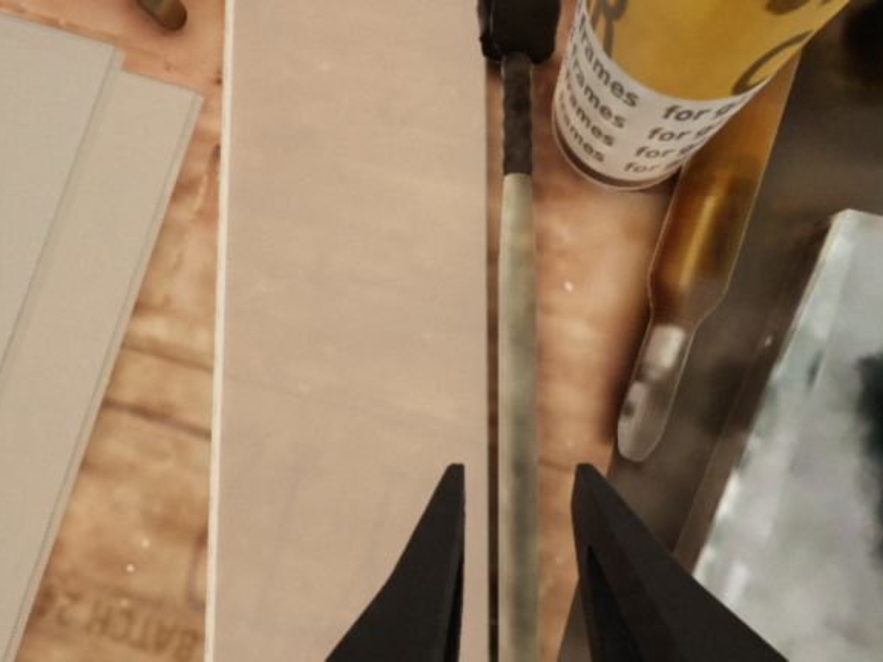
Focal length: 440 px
fingertips to pixel x=567, y=28, forward component along the gripper's pointing direction only? Tell me briefly. -> About 10.6cm along the axis.
How far would the fingers have to move in a straight line to touch pixel x=865, y=434? Tell me briefly. -> roughly 9.8cm
How far is pixel x=561, y=385 beyond where the jaws currently end, along the gripper axis? Tell me briefly. -> 4.2cm more.
Does pixel x=567, y=28 lie on the left-hand or right-hand side of the gripper? Tell me briefly. -> Looks like right.
Pixel x=561, y=385 right of the gripper? Reply YES or NO. -> YES.
Check the wrist cam and decide if the hand goes up or down to aim at pixel x=567, y=28. Tell me briefly. -> Looks like up.
